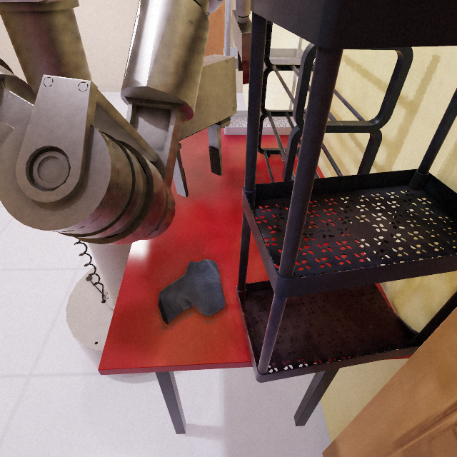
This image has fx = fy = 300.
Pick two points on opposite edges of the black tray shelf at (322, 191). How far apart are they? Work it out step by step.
Physical size ≈ 36.4 cm
Opposite edges: (242, 191), (454, 191)
Size in pixels = 454 − 242 = 212 px
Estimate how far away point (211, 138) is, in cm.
51.1
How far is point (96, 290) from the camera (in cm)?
128.0
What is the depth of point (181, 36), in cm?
26.8
